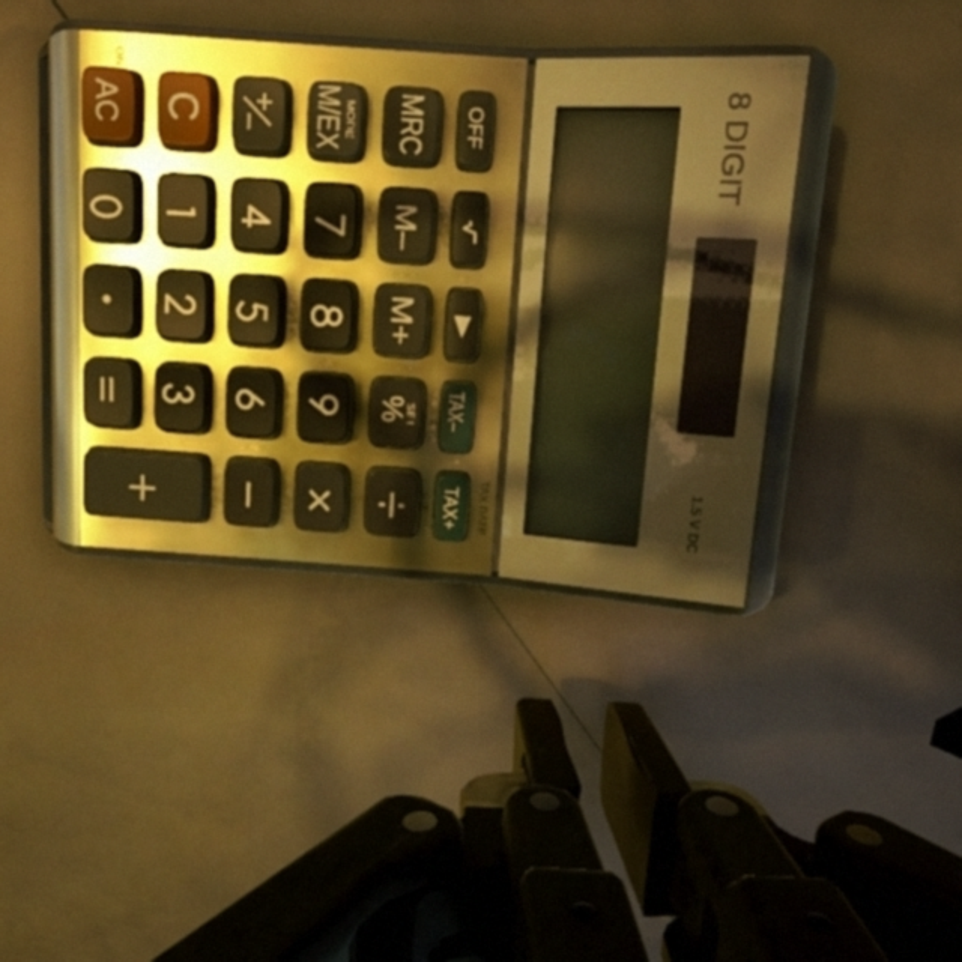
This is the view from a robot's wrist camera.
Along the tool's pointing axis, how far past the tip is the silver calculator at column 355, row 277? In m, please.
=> Roughly 0.008 m ahead of the tips.
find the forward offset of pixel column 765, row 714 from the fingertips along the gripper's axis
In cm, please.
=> 2.0 cm from the fingertips.
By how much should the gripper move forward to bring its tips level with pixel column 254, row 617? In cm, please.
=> Roughly 2.3 cm ahead of the tips.
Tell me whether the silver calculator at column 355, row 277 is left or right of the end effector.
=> The silver calculator at column 355, row 277? left.
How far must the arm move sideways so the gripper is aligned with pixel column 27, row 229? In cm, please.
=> Something like 11.1 cm left.
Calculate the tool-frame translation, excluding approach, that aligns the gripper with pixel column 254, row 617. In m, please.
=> Shift 0.068 m left and 0.021 m up.
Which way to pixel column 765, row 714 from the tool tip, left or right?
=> Right.
